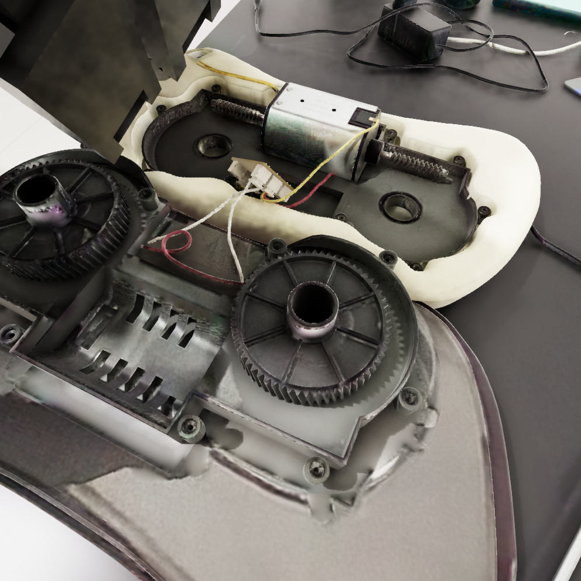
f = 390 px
[request] How long would a straight line from the silver motor @ (307, 113) to the black gear @ (26, 212) be?
[reply] 169 mm.
[request] What margin of depth does the black power adapter @ (411, 34) have over the silver motor @ (307, 113)?
[reply] 168 mm.
[request] Need to know if the spot at (210, 292) is further from the camera than the spot at (160, 550). Return a boolean.
[reply] True
[request] Is the black gear @ (26, 212) out past 400 mm from the camera? Return a boolean.
[reply] False
[request] Work out which of the spot at (396, 142) and the spot at (156, 255) is closer to the camera.
[reply] The spot at (156, 255).
[request] Which one's nearer, the spot at (293, 230) or the spot at (216, 292)?
[reply] The spot at (216, 292).
